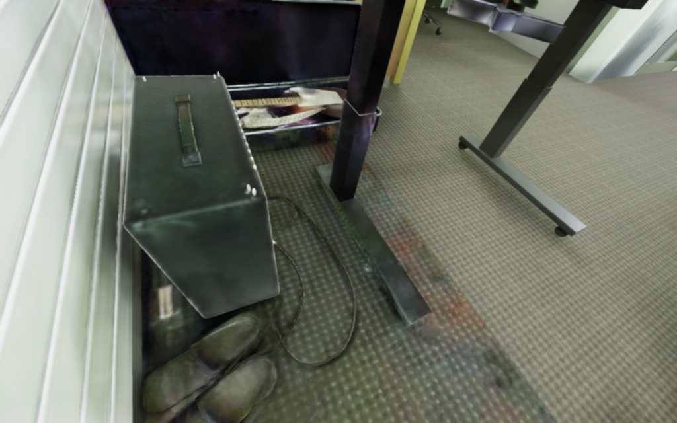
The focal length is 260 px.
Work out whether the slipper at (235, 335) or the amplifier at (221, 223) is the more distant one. Between the slipper at (235, 335) and the amplifier at (221, 223), the more distant from the lens is the slipper.
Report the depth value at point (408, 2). From the lens, point (408, 2) is about 1.459 meters away.
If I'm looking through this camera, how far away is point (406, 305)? The camera's distance to point (406, 305) comes out to 0.746 meters.
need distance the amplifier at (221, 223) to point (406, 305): The Euclidean distance from the amplifier at (221, 223) to point (406, 305) measures 0.545 meters.
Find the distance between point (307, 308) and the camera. In camera coordinates, point (307, 308) has a depth of 0.776 meters.
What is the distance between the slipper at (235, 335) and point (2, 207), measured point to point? Measured point to point, the slipper at (235, 335) and point (2, 207) are 0.492 meters apart.
